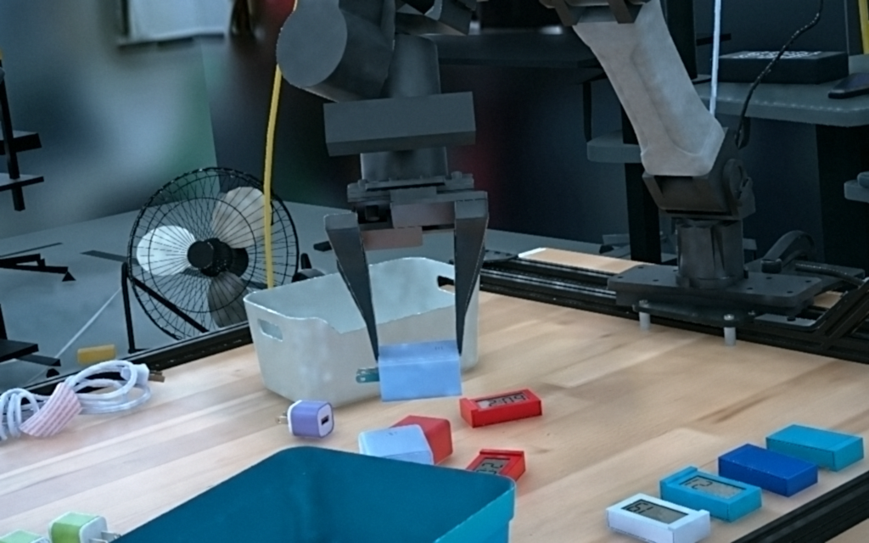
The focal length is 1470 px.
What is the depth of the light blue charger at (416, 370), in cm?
101.3
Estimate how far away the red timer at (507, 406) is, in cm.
120.1
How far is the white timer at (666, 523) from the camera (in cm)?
95.7
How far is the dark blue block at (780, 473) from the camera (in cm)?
99.5
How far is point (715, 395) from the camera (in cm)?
121.4
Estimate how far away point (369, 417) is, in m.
1.24
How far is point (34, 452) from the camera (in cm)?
123.9
